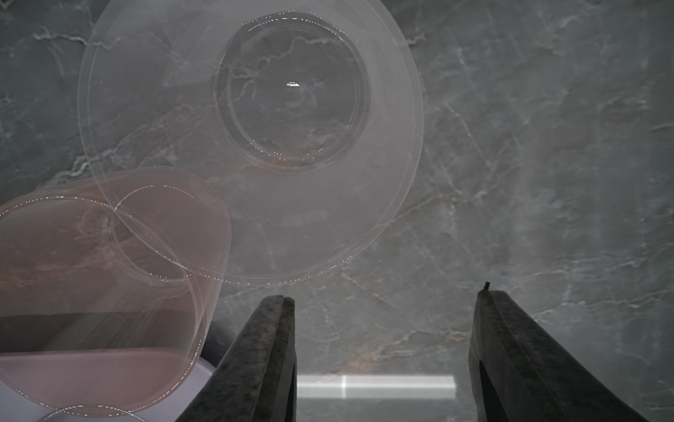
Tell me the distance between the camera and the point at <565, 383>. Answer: 7.1 cm
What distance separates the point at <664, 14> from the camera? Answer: 20.5 cm
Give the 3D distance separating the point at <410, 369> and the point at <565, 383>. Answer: 18.8 cm
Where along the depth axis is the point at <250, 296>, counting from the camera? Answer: 24.5 cm
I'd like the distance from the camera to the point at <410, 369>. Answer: 25.2 cm
